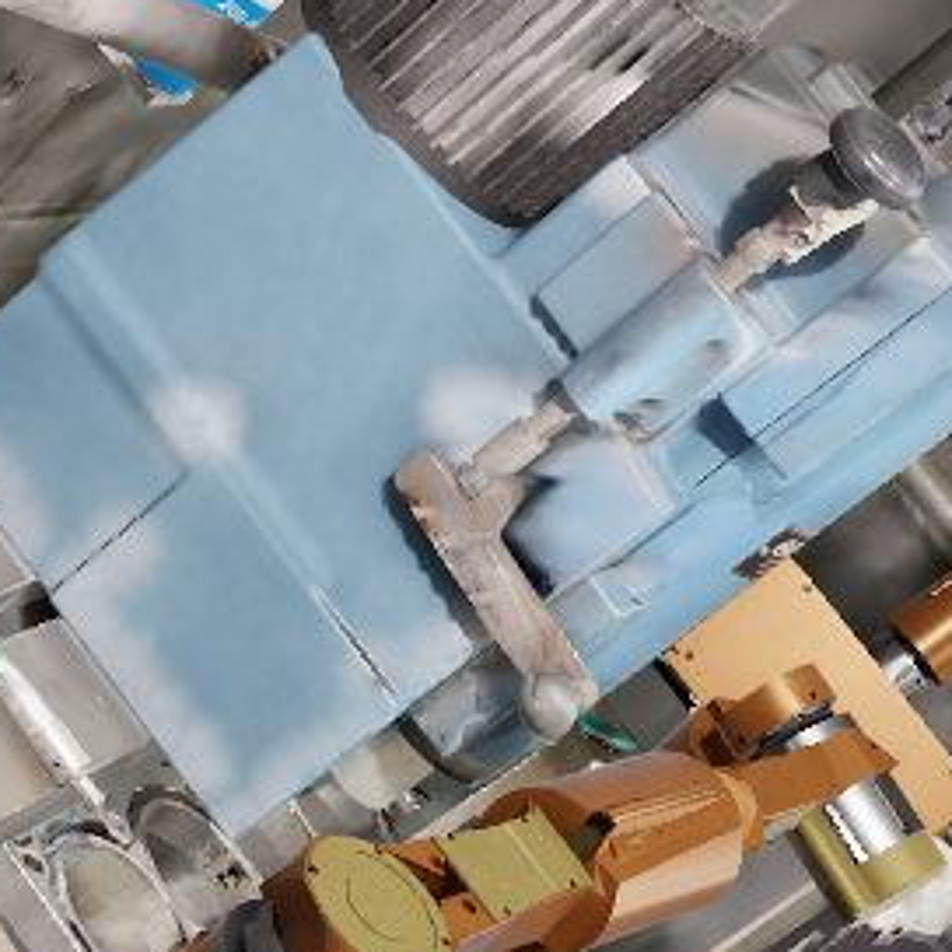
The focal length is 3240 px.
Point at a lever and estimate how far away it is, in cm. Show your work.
Position in the image: (456, 516)
Edges: (439, 451), (582, 713)
Apparent size = √((582 - 439)² + (713 - 451)²) = 298 px
Physical size ≈ 13.3 cm
Depth = focal length × physical size / apparent size = 3240 × 13.3 / 298 = 144.6 cm
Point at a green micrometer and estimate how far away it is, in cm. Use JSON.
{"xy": [40, 719], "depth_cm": 143.5}
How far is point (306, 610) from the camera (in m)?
1.492
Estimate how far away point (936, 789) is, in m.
1.635
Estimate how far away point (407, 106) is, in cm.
145.7
